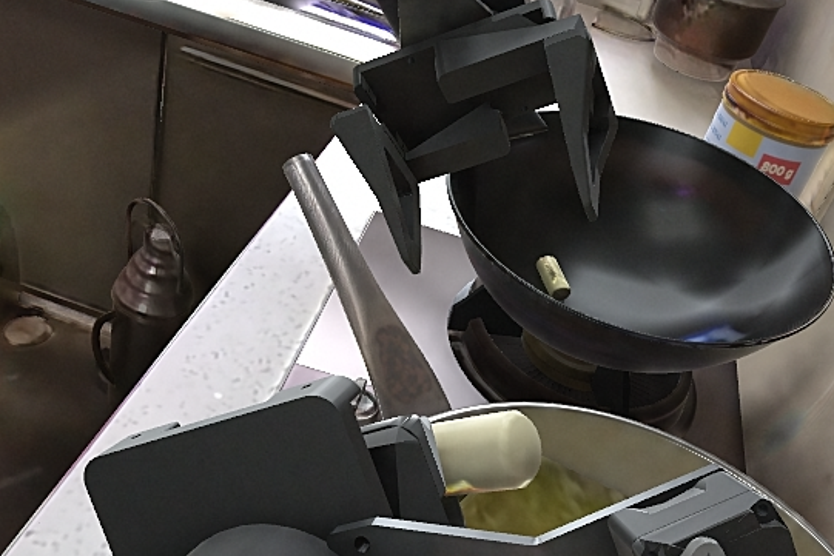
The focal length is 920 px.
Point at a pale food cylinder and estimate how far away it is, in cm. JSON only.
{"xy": [478, 448], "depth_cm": 26.0}
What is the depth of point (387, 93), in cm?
45.4
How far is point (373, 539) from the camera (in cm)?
18.0
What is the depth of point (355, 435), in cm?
18.4
